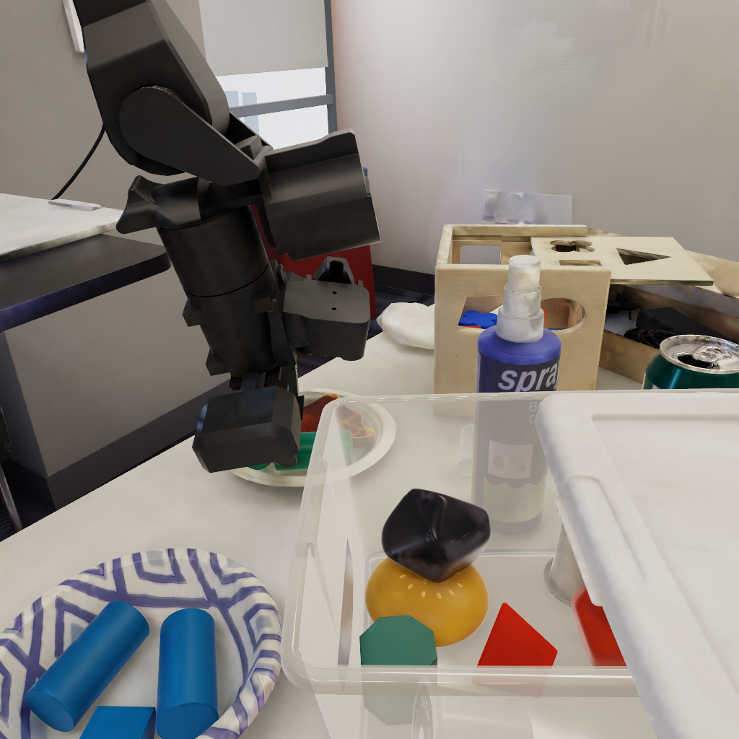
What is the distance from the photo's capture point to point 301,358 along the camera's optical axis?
8.024ft

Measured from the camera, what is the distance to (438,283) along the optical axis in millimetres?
532

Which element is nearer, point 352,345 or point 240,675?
point 240,675

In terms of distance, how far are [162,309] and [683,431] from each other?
1663mm

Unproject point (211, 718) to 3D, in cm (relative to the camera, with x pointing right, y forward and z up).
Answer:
(-7.6, 31.4, -16.8)

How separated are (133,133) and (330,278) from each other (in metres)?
0.169

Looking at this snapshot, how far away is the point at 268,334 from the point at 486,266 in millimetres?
198

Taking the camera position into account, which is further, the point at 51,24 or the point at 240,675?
the point at 51,24

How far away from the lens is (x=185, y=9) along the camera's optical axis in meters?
1.643

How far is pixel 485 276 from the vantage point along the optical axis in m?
0.524

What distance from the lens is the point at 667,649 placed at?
21.1 cm

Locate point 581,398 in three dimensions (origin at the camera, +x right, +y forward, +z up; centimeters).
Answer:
(11.1, 34.1, -1.5)

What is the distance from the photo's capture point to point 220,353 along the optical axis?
427 millimetres

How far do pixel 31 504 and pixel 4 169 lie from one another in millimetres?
853

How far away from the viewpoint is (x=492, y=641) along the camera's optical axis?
314 millimetres

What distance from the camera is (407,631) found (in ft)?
1.091

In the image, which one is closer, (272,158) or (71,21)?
(272,158)
